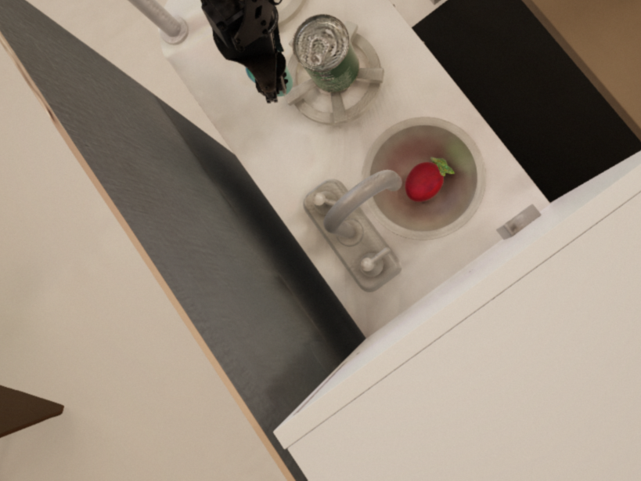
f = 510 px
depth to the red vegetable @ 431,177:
67.4 cm
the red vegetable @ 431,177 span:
7.3 cm
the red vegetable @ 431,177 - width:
4.6 cm
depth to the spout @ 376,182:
51.1 cm
